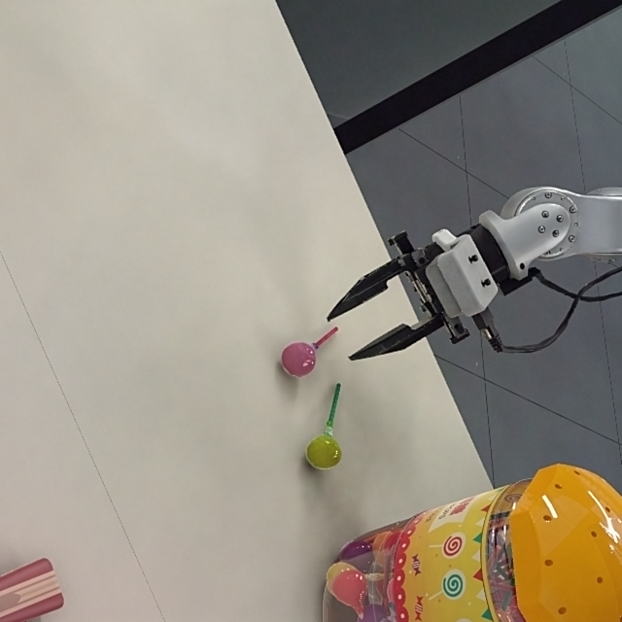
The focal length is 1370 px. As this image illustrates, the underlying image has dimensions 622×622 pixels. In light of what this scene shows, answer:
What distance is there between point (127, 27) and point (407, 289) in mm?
1667

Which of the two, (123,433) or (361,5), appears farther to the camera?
(361,5)

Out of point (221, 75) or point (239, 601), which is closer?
point (239, 601)

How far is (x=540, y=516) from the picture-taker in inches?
34.24

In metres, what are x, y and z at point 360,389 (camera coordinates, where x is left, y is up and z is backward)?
(-0.040, -0.063, -1.108)

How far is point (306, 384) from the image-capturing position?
3.478 ft

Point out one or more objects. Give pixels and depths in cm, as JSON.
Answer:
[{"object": "green lollipop", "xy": [316, 453], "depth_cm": 101.5}]

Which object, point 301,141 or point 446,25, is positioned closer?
point 301,141

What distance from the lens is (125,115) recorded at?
3.318 feet

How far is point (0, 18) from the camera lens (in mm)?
949

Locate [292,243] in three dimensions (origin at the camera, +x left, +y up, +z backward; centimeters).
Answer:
(1.5, 5.5, -110.7)

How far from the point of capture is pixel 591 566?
861mm

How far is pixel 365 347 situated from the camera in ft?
3.505

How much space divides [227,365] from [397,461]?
0.627ft

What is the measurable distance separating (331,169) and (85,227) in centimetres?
30.6

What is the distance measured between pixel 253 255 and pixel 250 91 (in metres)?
0.155

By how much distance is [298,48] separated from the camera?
247.8 centimetres

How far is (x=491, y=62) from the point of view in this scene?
1.982m
